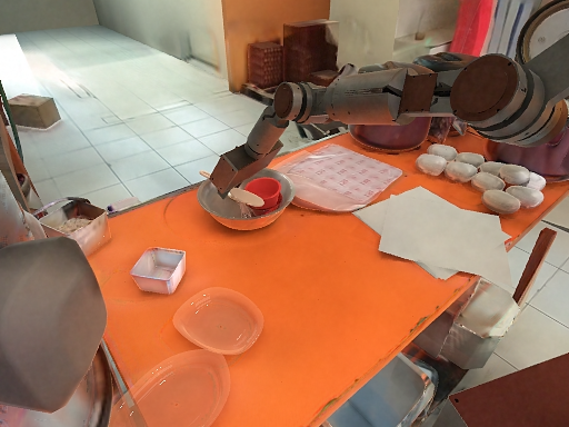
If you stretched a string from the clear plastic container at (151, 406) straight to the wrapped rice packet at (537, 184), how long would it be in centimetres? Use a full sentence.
In the real scene, the clear plastic container at (151, 406) and the wrapped rice packet at (537, 184) are separated by 103.4 centimeters, point to point.
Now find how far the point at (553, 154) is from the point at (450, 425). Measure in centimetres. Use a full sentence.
Taking depth into account, the point at (450, 425) and the point at (553, 154) are 85.5 centimeters apart.
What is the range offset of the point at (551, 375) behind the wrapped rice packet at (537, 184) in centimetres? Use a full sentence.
The depth of the point at (551, 375) exceeds that of the wrapped rice packet at (537, 184) by 20.8 centimeters.
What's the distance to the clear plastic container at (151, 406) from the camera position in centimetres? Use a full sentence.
The camera sees the clear plastic container at (151, 406) at a depth of 52.9 centimeters.
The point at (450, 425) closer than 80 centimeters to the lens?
no
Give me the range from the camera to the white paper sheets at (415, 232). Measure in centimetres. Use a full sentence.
Relative to the camera, the white paper sheets at (415, 232) sits at a depth of 85.3 centimeters.
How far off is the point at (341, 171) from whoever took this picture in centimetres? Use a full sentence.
The estimated depth of the point at (341, 171) from the camera is 109.2 centimeters.
